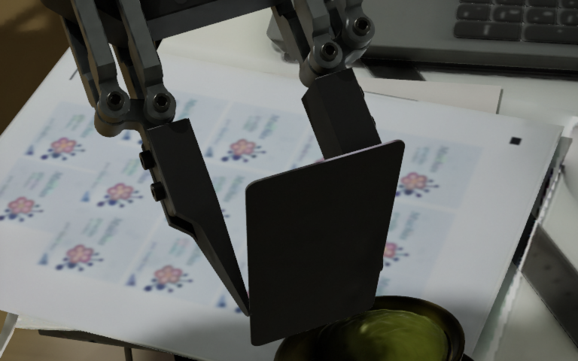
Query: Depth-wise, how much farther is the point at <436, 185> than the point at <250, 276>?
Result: 14.8 inches farther.
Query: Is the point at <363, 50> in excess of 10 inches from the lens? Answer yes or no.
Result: Yes
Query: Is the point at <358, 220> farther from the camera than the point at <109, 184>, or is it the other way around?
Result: The point at <109, 184> is deeper.
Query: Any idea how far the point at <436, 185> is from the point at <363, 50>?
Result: roughly 13.5 inches
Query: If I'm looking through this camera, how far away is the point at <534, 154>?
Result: Approximately 32.1 inches.
